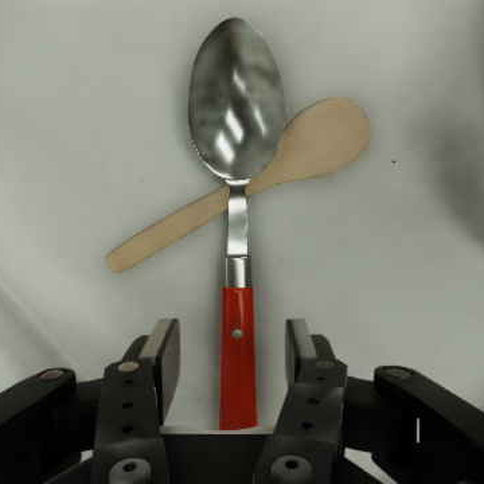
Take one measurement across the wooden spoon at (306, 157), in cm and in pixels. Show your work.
Real size ≈ 2.5 cm
Endpoints: (289, 123), (316, 177)
Size in the image = √((316 - 289)² + (177 - 123)²) = 60 px
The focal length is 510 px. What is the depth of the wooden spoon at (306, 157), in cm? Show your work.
Distance = focal length · real size / size in the image = 510 · 2.5 / 60 = 21.2 cm
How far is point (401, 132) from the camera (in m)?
0.219
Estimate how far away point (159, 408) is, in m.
0.148
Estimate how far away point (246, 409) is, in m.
0.229
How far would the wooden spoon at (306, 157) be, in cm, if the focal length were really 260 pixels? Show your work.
Distance = focal length · real size / size in the image = 260 · 2.5 / 60 = 10.8 cm
